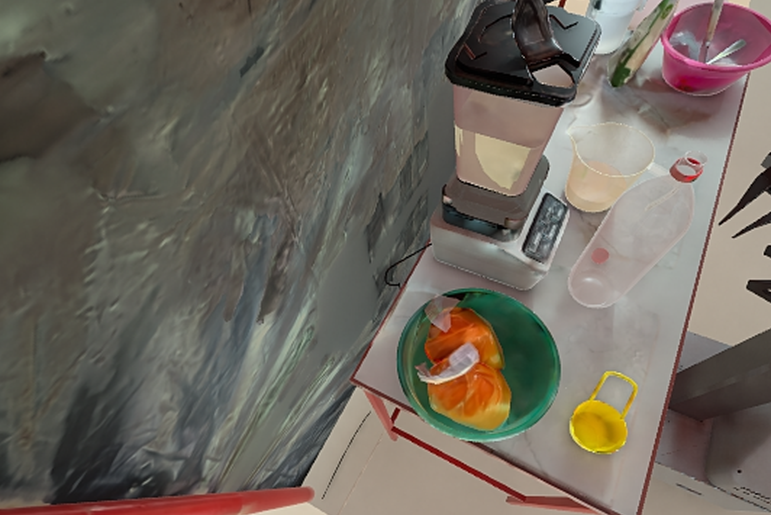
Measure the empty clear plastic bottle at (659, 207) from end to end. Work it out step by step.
Actual span ≈ 31.2 cm
Endpoints: (572, 295), (708, 159)
Span in the image = √((708 - 572)² + (295 - 159)²) = 192 px
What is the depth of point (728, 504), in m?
1.282
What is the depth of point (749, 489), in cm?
112.4
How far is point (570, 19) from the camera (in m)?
0.480
